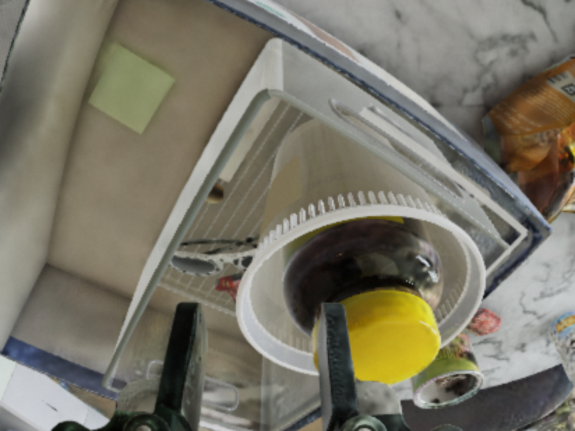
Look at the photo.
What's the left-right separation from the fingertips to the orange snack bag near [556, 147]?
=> right 18.3 centimeters
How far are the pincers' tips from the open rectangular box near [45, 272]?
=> 31.3 centimeters
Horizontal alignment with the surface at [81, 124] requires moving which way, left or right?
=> left
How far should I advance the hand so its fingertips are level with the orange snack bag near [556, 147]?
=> 11.2 centimeters
